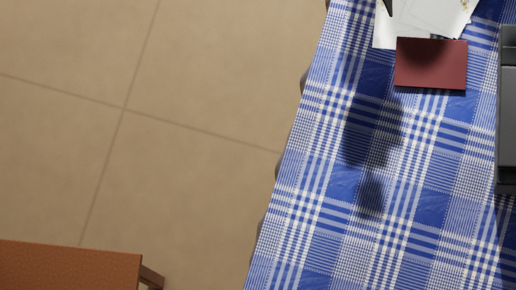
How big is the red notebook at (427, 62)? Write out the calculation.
Physical size ≈ 15.0 cm
Endpoints: (395, 61), (466, 65)
Apparent size = √((466 - 395)² + (65 - 61)²) = 71 px
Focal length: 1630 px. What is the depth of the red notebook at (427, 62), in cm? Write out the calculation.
Depth = focal length · physical size / apparent size = 1630 · 15.0 / 71 = 344.4 cm
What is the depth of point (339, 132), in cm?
338.3
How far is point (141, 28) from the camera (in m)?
4.195
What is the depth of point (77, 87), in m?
4.164
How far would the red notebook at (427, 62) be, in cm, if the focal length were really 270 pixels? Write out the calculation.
Depth = focal length · physical size / apparent size = 270 · 15.0 / 71 = 57.0 cm
